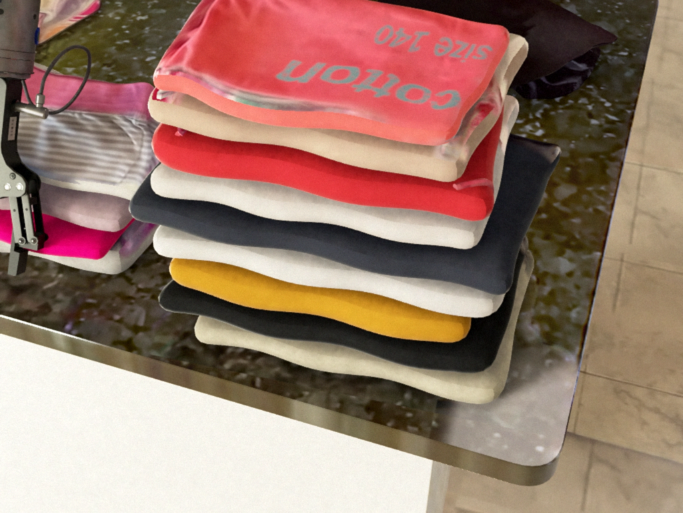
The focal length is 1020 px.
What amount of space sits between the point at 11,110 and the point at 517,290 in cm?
41.5

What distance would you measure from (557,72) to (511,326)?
0.358m

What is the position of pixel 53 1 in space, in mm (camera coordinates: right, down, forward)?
(-317, -280, 1118)

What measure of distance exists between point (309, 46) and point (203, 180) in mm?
116

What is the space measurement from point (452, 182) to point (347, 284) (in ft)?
0.365

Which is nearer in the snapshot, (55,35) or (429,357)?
(429,357)

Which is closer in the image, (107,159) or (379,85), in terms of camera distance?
(379,85)

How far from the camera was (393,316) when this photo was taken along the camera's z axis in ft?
2.336

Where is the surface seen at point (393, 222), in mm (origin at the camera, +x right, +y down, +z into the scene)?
(34, -23, 668)

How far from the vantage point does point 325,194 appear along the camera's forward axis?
0.665 m

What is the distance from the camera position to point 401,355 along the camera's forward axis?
2.392 feet

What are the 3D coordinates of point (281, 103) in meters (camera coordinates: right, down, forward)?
(-0.037, -0.094, 0.628)

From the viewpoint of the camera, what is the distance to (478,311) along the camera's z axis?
690 millimetres

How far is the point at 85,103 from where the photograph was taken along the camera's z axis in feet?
2.838

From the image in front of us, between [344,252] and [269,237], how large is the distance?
5.3 cm

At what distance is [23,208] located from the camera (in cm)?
78.4

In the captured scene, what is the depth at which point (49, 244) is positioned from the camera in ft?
2.630

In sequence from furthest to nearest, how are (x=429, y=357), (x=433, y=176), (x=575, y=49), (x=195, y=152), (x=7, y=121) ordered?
(x=575, y=49) → (x=7, y=121) → (x=429, y=357) → (x=195, y=152) → (x=433, y=176)

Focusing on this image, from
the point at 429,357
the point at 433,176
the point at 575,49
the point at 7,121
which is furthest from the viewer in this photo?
the point at 575,49

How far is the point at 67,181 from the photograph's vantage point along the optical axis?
0.802 meters

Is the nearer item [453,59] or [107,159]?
[453,59]

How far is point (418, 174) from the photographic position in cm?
63.7

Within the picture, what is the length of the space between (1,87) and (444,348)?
0.383 meters
